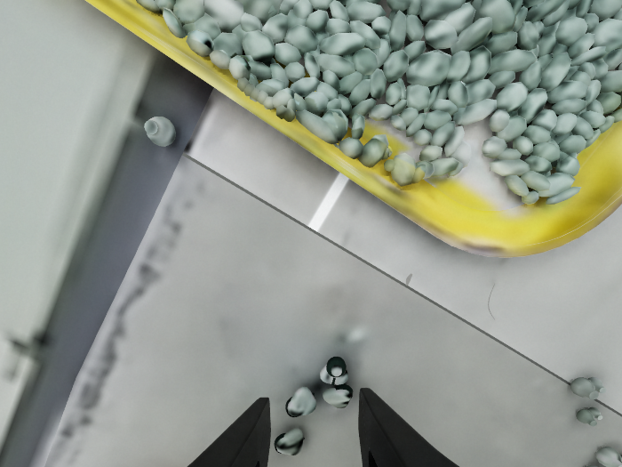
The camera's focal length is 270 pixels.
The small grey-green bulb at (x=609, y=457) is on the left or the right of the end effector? right
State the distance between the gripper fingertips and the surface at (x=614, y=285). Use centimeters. 11.8 cm
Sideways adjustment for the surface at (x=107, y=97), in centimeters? 6.8 cm left
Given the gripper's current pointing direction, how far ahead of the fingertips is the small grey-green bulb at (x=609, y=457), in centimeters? 2.3 cm
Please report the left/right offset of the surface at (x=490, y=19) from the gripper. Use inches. 1.8 in right
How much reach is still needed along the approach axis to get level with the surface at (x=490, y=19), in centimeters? 1.6 cm
